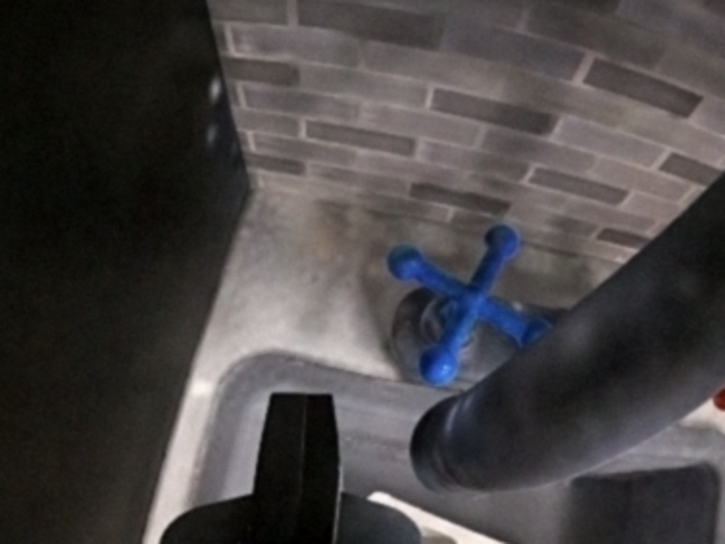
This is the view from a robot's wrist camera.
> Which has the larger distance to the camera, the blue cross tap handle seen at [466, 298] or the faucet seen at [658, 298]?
The blue cross tap handle
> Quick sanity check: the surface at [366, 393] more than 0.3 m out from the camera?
No
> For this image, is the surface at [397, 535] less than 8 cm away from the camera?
Yes
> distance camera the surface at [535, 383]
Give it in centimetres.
Approximately 5.1 cm
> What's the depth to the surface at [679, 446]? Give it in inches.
Approximately 7.4 in
